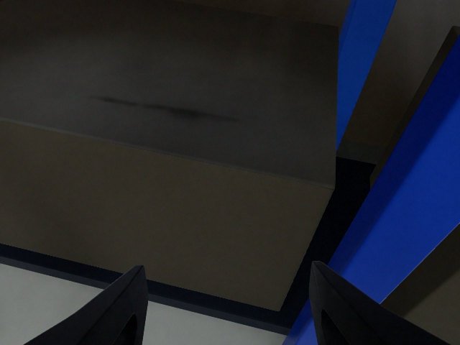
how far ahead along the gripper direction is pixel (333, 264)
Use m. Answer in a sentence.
To be level with pixel (333, 264), the gripper must still advance 0.220 m.

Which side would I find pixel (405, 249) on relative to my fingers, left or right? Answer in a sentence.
To reach pixel (405, 249), the hand has to go right.

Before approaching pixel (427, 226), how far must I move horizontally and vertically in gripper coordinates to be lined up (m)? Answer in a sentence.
The alignment correction needed for pixel (427, 226) in the gripper frame is 0.158 m right and 0.076 m down.

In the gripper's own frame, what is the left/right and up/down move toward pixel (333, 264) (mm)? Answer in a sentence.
To center pixel (333, 264) on the tool axis, the gripper moves 121 mm right and 182 mm down.

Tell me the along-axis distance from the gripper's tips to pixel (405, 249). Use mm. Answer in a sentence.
In the pointing direction, the distance still to close between the jaws and pixel (405, 249) is 153 mm.

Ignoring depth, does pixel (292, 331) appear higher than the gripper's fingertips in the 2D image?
No.

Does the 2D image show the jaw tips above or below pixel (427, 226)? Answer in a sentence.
In the 2D image, the jaw tips are below pixel (427, 226).

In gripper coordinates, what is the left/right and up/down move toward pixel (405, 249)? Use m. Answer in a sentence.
The in-plane displacement from the gripper axis to pixel (405, 249) amounts to 0.154 m right and 0.109 m down.

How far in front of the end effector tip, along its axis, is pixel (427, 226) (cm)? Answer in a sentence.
The forward distance from the fingertips along the tool axis to pixel (427, 226) is 13.8 cm.

